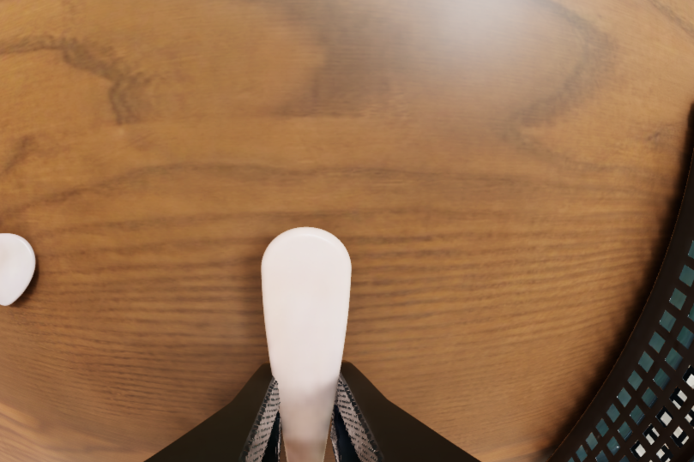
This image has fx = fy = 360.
| lateral correction for the dark plastic container at [673, 353] | right |
| in-hand camera vertical offset from the gripper axis to the dark plastic container at [673, 353] | 56 millimetres down |
| TCP to the dark plastic container at [673, 353] along tool axis | 13 millimetres |
